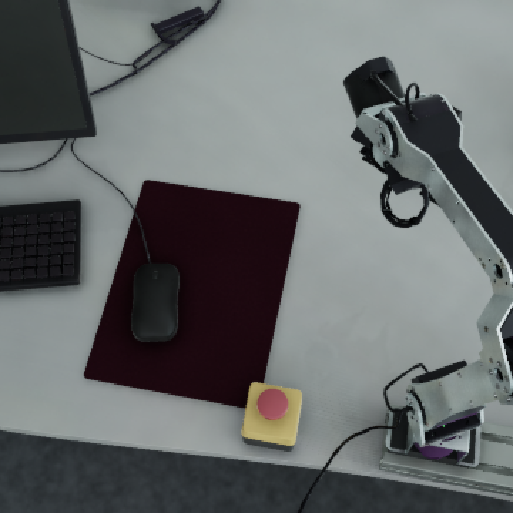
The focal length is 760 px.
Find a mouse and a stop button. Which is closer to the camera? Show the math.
Mouse: at (163, 294), depth ≈ 110.0 cm
Stop button: at (262, 425), depth ≈ 98.7 cm
Compare the depths: 98.7 < 110.0
Closer: stop button
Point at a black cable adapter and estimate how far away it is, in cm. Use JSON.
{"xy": [191, 16], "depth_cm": 141.2}
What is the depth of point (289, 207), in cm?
121.8
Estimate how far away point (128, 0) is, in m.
1.457
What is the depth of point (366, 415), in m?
1.051
